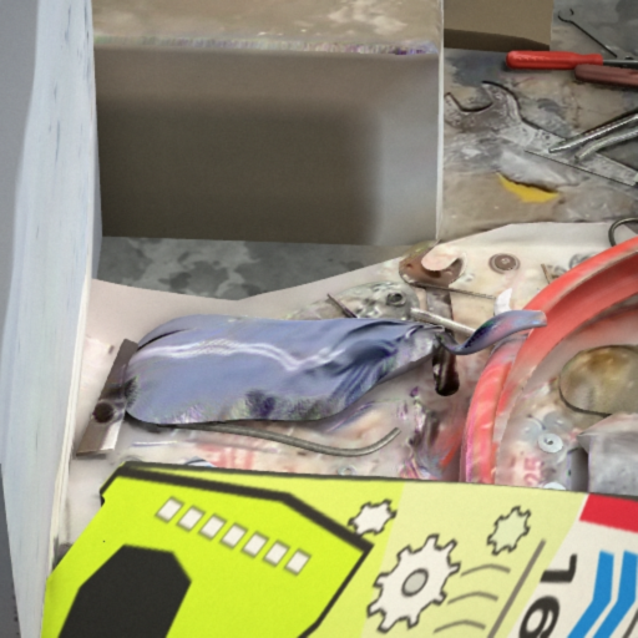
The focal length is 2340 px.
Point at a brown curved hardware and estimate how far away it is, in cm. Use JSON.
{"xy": [408, 264], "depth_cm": 197.5}
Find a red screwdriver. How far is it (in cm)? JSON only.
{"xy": [557, 60], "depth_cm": 215.1}
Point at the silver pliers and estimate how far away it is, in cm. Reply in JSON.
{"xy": [581, 140], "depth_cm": 208.4}
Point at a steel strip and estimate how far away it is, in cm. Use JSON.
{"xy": [102, 424], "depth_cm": 182.9}
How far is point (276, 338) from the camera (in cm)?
187.6
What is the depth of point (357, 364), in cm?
186.0
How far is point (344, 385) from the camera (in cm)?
185.0
